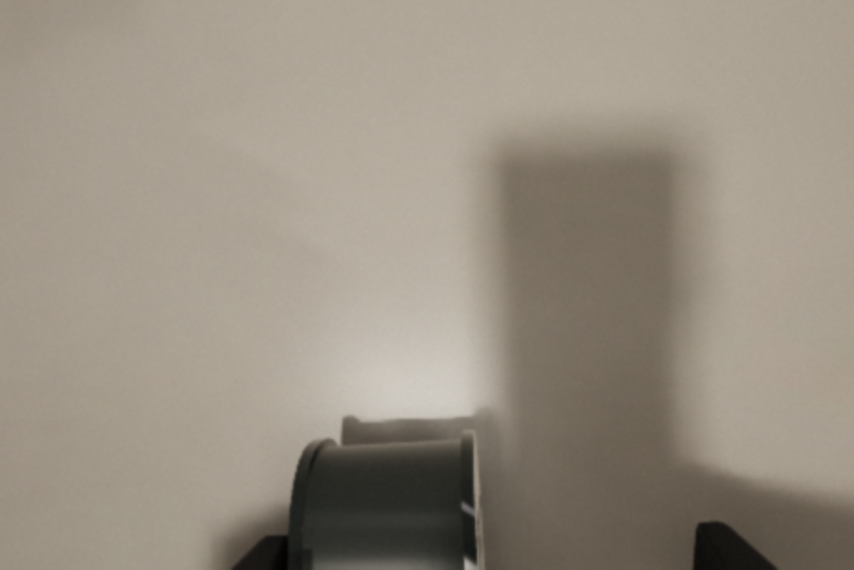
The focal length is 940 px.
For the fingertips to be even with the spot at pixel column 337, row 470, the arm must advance 5 millimeters.
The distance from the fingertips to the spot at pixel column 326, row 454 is 24 millimeters.
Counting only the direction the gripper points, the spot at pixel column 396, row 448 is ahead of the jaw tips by 11 millimeters.
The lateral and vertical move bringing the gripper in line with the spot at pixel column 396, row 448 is 12 millimeters to the left and 8 millimeters up.
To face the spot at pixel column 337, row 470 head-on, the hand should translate 18 millimeters to the left and 10 millimeters up.
